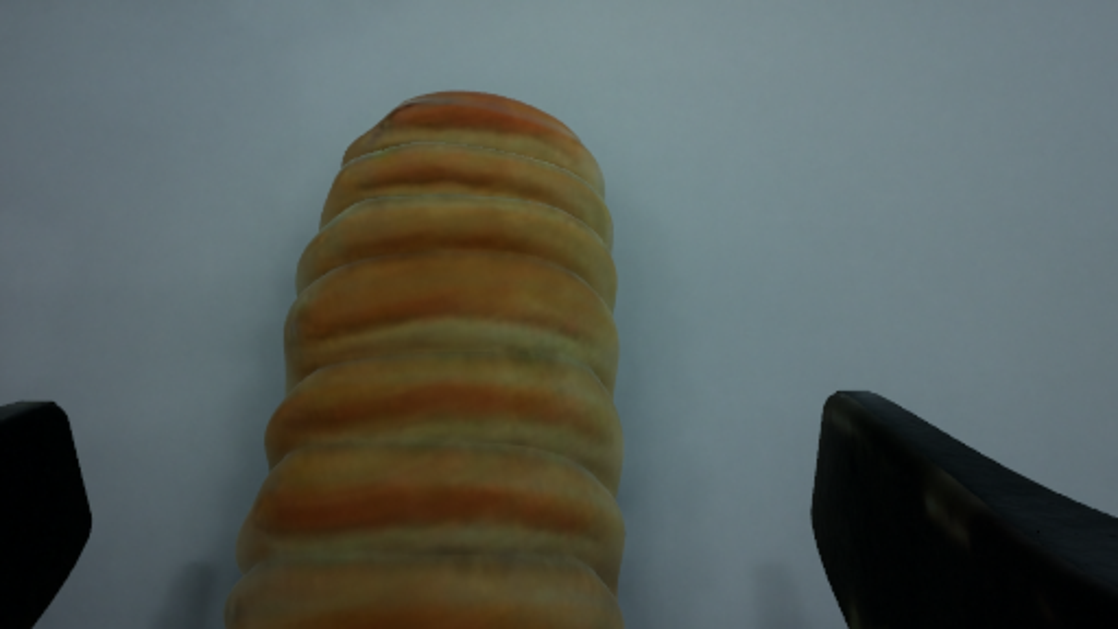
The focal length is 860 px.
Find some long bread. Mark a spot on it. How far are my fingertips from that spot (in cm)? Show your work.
Where the fingertips would meet: pixel (449, 457), depth ~ 11.7 cm
Long bread: pixel (481, 302), depth ~ 14.8 cm
Forward = object depth - fingertip depth = 14.8 - 11.7 = 3.1 cm
Right of the fingertips ~ 0.1 cm
Down from the fingertips ~ -2.2 cm
Straight-line distance = sqrt(forward**2 + right**2 + down**2) = sqrt(3.1**2 + 0.1**2 + (-2.2)**2) = 3.8 cm
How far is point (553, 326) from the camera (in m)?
0.15
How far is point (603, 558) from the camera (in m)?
0.14
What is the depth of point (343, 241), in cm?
16.3
